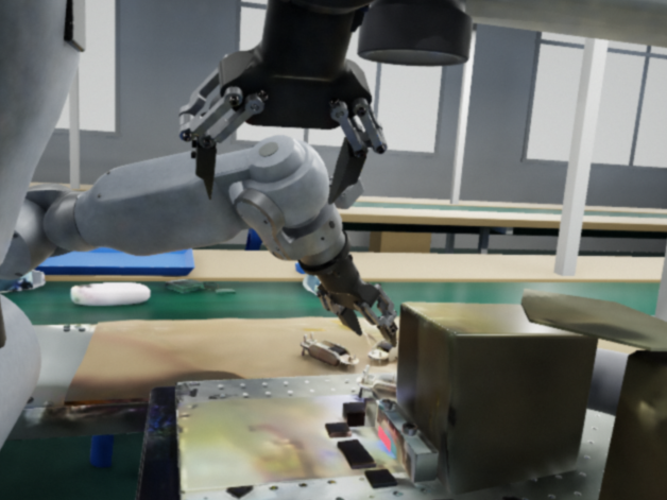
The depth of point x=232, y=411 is 594 mm.
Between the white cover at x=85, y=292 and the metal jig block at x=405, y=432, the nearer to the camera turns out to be the metal jig block.
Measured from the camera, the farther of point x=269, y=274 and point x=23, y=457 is point x=23, y=457.
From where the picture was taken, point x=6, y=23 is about 320 mm away.
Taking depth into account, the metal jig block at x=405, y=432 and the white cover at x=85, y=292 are 727 mm apart.
